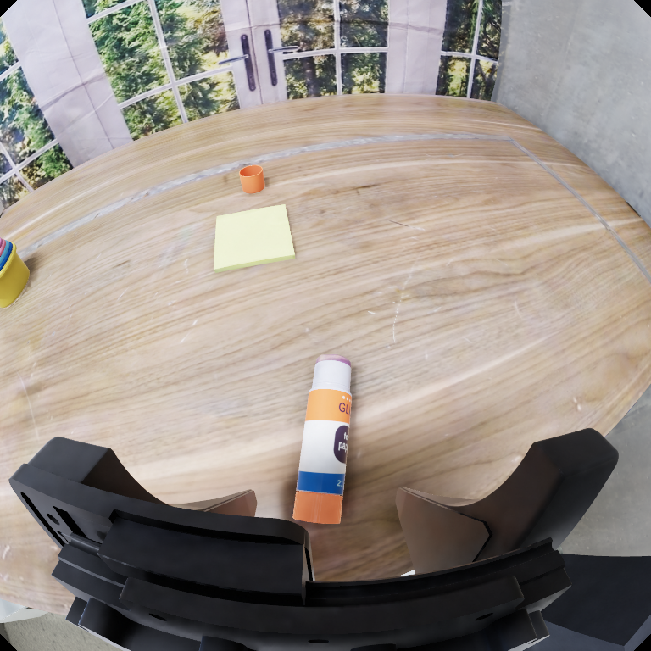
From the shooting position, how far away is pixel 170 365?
219 mm

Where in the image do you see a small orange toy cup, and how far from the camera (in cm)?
(255,184), 32.1 cm

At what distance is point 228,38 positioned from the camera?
374 millimetres

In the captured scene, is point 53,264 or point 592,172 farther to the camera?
point 592,172

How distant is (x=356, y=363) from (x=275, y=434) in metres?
0.077

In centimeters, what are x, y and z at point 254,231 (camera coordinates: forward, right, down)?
(28.8, -6.9, -9.2)

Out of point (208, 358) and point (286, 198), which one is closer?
point (208, 358)

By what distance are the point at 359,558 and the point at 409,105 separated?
0.726 metres

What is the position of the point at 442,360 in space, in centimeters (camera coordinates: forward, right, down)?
(22.2, 8.8, 2.7)

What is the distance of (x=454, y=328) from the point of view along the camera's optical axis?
0.237m

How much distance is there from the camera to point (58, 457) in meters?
0.041

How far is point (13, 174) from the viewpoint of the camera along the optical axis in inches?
14.29

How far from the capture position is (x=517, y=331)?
0.235 meters

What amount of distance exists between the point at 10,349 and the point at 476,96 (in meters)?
1.124

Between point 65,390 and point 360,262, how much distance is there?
29.6 cm

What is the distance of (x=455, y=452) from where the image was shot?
0.186 meters

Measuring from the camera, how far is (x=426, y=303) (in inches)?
9.83

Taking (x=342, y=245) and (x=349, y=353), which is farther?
(x=342, y=245)
